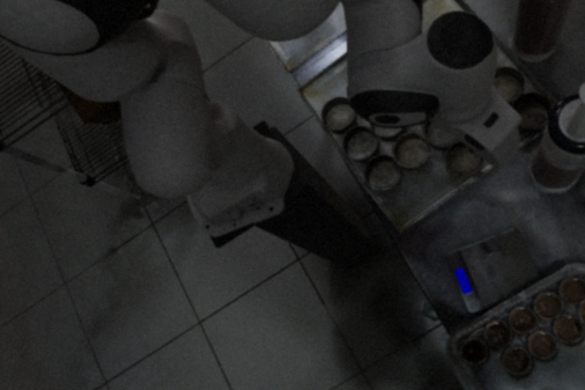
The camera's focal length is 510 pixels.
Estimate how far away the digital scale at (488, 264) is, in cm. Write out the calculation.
Physical size ≈ 12.8 cm
Edge pixels: (456, 285), (530, 254)
Size in the image = √((530 − 456)² + (285 − 254)²) = 80 px
Depth = focal length × physical size ÷ size in the image = 510 × 12.8 ÷ 80 = 81.6 cm
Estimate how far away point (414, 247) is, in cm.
89.7
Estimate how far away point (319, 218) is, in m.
1.19
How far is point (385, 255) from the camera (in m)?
1.82
